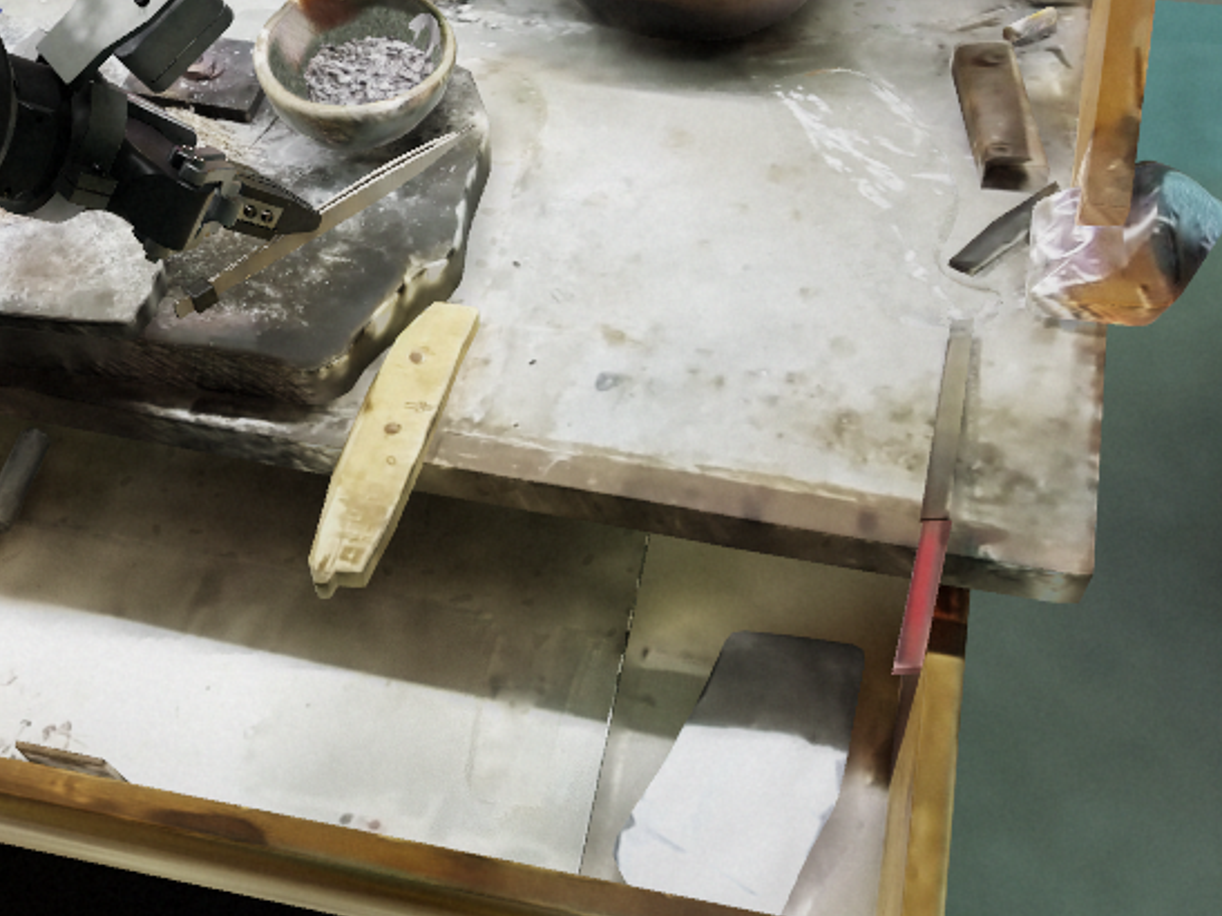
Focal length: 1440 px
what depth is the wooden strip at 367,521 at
24.2 inches
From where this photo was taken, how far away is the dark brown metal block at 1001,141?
28.3 inches
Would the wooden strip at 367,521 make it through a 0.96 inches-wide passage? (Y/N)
N
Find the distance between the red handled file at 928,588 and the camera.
23.1 inches
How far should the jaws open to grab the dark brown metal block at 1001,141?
1.3 inches
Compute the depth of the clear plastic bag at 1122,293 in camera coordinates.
25.7 inches
